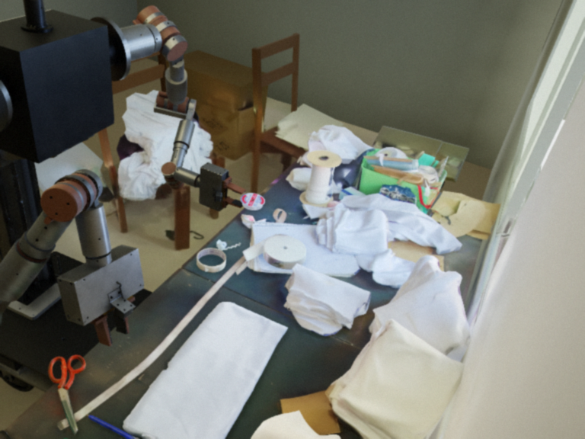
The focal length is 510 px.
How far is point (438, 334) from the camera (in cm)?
115.2
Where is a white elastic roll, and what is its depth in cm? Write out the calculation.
Pixel: (293, 252)
Edge pixels: (253, 245), (306, 256)
Apparent size = √((306 - 253)² + (256 - 245)²) = 54 px
Actual size ≈ 15.1 cm
Distance = focal length × actual size / apparent size = 510 × 15.1 / 54 = 142.6 cm
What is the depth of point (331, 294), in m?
1.301
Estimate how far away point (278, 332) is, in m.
1.235
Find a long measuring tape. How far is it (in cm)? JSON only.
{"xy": [169, 339], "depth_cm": 119.1}
